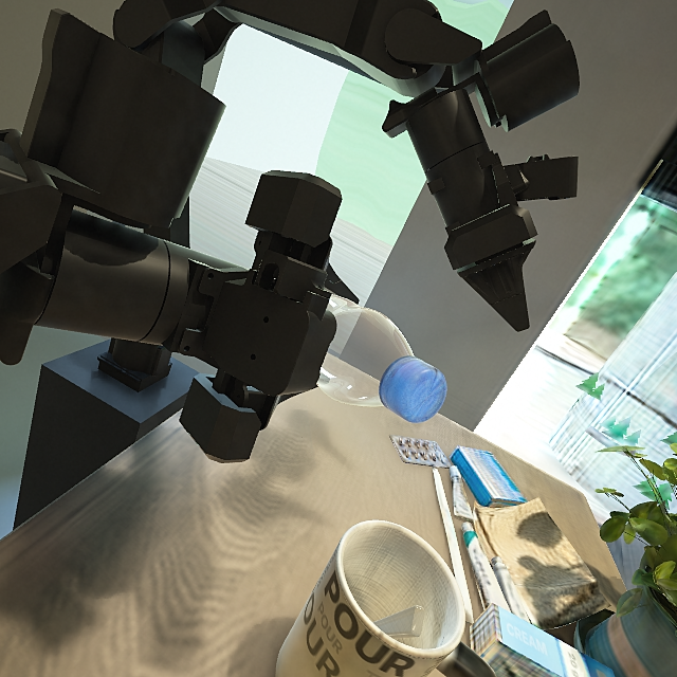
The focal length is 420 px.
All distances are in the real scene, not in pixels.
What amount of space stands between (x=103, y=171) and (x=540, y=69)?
31.9 centimetres

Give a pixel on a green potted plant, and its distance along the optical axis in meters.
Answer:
(650, 646), 0.391 meters

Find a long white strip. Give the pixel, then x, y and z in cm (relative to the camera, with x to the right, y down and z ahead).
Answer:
[455, 557], at (13.5, 25.4, 48.7)

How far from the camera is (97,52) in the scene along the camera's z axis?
0.15 m

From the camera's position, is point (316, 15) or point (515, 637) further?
point (515, 637)

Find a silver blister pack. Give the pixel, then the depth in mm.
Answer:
[419, 456], 651 mm

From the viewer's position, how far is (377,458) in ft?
1.98

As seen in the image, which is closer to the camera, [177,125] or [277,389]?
[177,125]

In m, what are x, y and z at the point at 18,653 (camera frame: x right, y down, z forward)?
(-0.201, 0.198, 0.265)

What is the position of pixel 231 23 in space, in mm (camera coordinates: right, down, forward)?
(-106, -311, 416)

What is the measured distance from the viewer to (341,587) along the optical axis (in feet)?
0.82

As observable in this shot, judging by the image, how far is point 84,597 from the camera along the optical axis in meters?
0.31

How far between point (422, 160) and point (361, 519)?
0.39 metres

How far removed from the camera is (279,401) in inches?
11.71

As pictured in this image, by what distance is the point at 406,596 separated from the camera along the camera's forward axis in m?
0.32

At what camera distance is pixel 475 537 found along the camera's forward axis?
516 millimetres

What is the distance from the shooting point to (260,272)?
0.655 feet

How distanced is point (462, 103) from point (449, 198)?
0.245ft

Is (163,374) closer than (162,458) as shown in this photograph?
No

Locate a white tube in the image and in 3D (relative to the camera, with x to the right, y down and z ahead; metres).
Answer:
[506,577], at (0.192, 0.273, 0.482)

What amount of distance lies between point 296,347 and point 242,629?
266 mm
